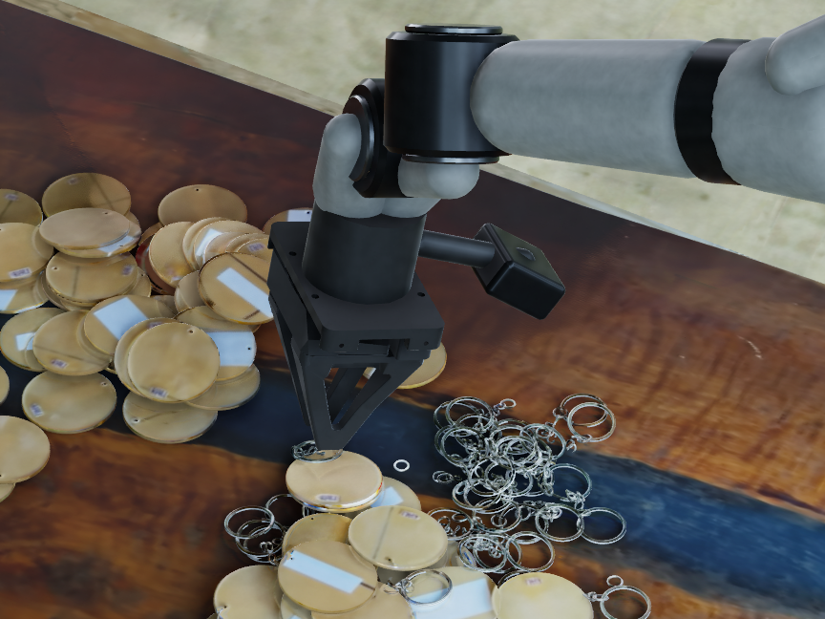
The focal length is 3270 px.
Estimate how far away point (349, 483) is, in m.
1.71
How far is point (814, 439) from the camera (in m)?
1.77
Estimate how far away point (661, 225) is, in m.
2.33
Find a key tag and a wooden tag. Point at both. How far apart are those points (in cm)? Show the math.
Key tag: pixel (476, 612), depth ≈ 165.0 cm
Wooden tag: pixel (175, 361), depth ≈ 176.6 cm
Difference in the image plane ≈ 20.7 cm
Depth difference = 176.6 − 165.0 = 11.6 cm
Straight-line distance = √(difference in the image plane² + depth difference²) = √(20.7² + 11.6²) = 23.7 cm
